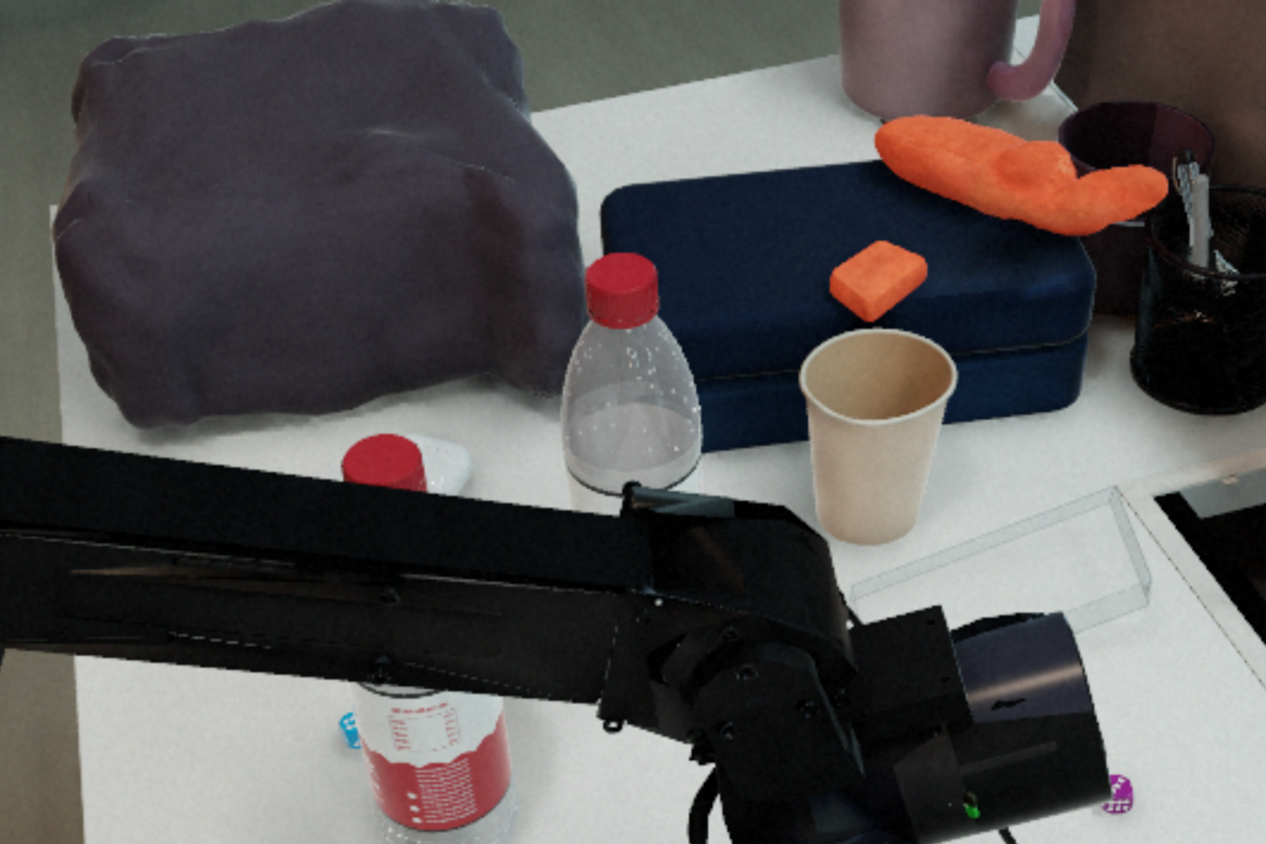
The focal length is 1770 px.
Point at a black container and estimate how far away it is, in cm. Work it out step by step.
Position in the image: (1195, 382)
Endpoints: (1180, 410), (1248, 186)
Size in pixels = √((1248 − 1180)² + (410 − 186)²) = 234 px
Physical size ≈ 12.9 cm
Depth = focal length × physical size ÷ size in pixels = 1770 × 12.9 ÷ 234 = 97.6 cm
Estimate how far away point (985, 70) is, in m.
1.208
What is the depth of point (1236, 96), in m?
1.005
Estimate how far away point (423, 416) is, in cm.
103.1
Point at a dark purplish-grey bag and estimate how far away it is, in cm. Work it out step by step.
Position in the image: (251, 239)
Endpoints: (52, 231), (576, 188)
Size in pixels = √((576 − 52)² + (231 − 188)²) = 526 px
Physical size ≈ 28.0 cm
Depth = focal length × physical size ÷ size in pixels = 1770 × 28.0 ÷ 526 = 94.2 cm
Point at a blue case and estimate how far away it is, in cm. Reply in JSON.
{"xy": [1033, 389], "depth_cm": 97.9}
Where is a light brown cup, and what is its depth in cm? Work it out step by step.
Position in the image: (878, 480)
Endpoints: (877, 329), (877, 545)
Size in pixels = 545 − 329 = 216 px
Physical size ≈ 11.3 cm
Depth = focal length × physical size ÷ size in pixels = 1770 × 11.3 ÷ 216 = 92.6 cm
